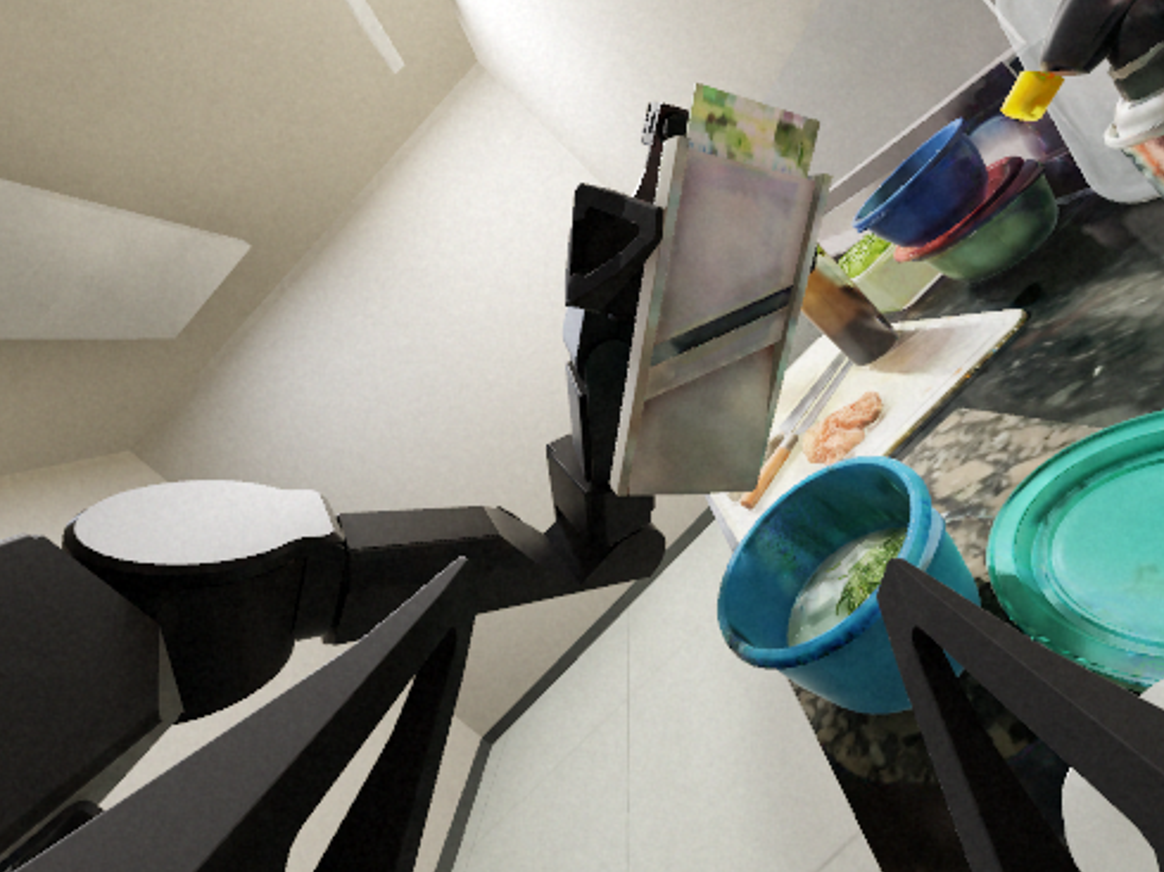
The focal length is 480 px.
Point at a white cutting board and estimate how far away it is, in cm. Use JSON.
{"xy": [934, 362], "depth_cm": 60.1}
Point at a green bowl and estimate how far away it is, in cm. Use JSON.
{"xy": [1025, 212], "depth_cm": 59.7}
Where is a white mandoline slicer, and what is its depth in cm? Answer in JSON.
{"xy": [744, 245], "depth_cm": 23.4}
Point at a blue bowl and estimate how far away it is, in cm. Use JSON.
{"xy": [796, 545], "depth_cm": 40.7}
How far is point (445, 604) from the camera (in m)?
0.099
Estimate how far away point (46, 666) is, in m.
0.205
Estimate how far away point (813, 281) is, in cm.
70.9
